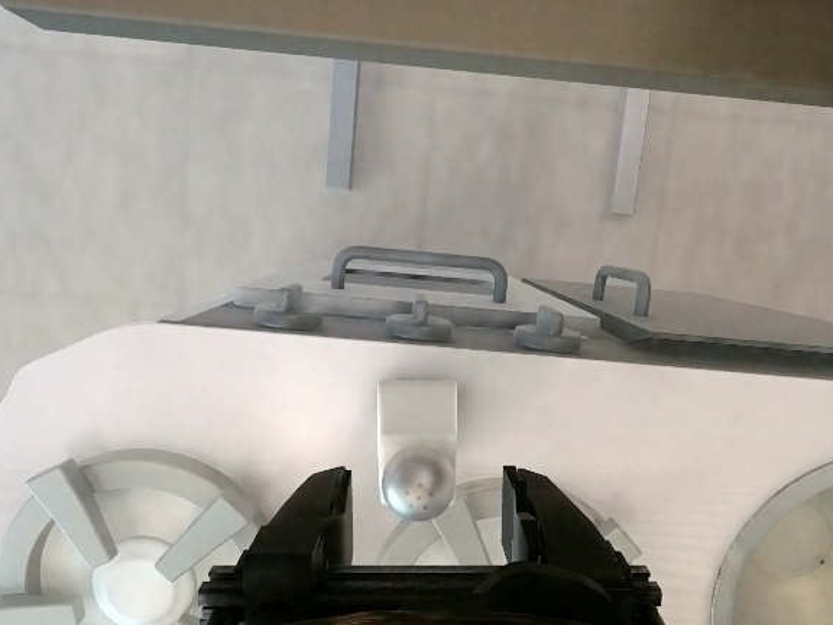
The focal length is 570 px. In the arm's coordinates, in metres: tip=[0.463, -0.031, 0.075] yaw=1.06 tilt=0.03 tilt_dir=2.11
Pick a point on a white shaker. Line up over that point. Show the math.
White shaker: pixel (415, 447)
Where the gripper would land: (427, 481)
Gap right in the image ~ -0.004 m
Gap up in the image ~ 0.008 m
Image right, in the arm's axes = (cos(yaw), sin(yaw)) = (cos(1.06), sin(1.06)) = (0.489, 0.872)
Image up, in the arm's axes = (-sin(yaw), cos(yaw)) = (-0.872, 0.489)
Move = gap right * image right + gap up * image up = -0.004 * (0.489, 0.872) + 0.008 * (-0.872, 0.489) = (-0.009, 0.000) m
Target = tip + move = (0.463, -0.031) + (-0.009, 0.000) = (0.454, -0.031) m
Length of the move = sqrt((-0.009)**2 + 0.000**2) = 0.009 m
Lined up already (within 0.02 m)? 0.009 < 0.02, so yes
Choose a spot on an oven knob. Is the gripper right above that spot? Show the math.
Oven knob: pixel (424, 321)
Where the gripper would land: (427, 481)
Gap right in the image ~ 0.002 m
Gap up in the image ~ 0.034 m
Image right, in the arm's axes = (cos(yaw), sin(yaw)) = (cos(1.06), sin(1.06)) = (0.489, 0.872)
Image up, in the arm's axes = (-sin(yaw), cos(yaw)) = (-0.872, 0.489)
Move = gap right * image right + gap up * image up = 0.002 * (0.489, 0.872) + 0.034 * (-0.872, 0.489) = (-0.029, 0.018) m
Target = tip + move = (0.463, -0.031) + (-0.029, 0.018) = (0.434, -0.013) m
Length of the move = sqrt((-0.029)**2 + 0.018**2) = 0.034 m
Lined up (within 0.02 m)? 0.034 >= 0.02, so no
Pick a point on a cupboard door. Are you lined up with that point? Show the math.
Cupboard door: pixel (631, 316)
Where the gripper would land: (427, 481)
Gap right in the image ~ 0.144 m
Gap up in the image ~ 0.023 m
Image right, in the arm's axes = (cos(yaw), sin(yaw)) = (cos(1.06), sin(1.06)) = (0.489, 0.872)
Image up, in the arm's axes = (-sin(yaw), cos(yaw)) = (-0.872, 0.489)
Move = gap right * image right + gap up * image up = 0.144 * (0.489, 0.872) + 0.023 * (-0.872, 0.489) = (0.050, 0.137) m
Target = tip + move = (0.463, -0.031) + (0.050, 0.137) = (0.513, 0.106) m
Length of the move = sqrt(0.050**2 + 0.137**2) = 0.146 m
Lined up (within 0.02 m)? 0.146 >= 0.02, so no
